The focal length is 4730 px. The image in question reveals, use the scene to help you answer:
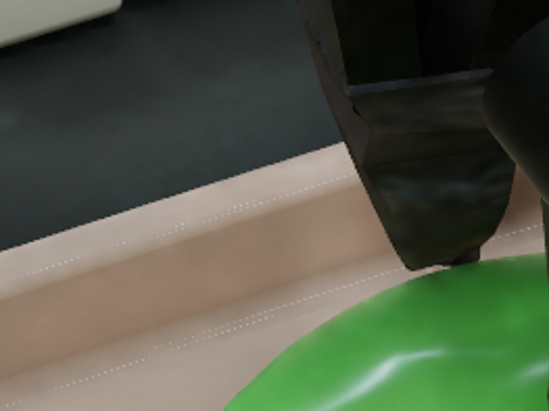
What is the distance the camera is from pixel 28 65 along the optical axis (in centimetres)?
60.3

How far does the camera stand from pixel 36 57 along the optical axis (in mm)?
604

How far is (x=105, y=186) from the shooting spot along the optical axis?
23.05 inches

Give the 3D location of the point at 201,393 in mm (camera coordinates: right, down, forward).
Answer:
(-9, 22, 554)

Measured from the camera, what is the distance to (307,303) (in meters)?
0.566

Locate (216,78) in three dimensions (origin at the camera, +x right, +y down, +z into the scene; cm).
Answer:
(-0.7, -1.6, 60.1)

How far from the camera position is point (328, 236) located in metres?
0.567

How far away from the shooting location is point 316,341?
1.722 ft

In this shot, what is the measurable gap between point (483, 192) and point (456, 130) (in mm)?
10

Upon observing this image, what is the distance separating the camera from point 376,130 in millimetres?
525

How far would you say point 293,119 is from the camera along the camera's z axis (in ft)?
1.952

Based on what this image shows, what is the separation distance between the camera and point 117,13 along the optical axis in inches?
24.04

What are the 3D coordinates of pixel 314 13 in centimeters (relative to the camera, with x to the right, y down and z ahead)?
(0.4, -2.1, 52.4)

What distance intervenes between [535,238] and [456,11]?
5.3 centimetres

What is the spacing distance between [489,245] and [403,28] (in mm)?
60
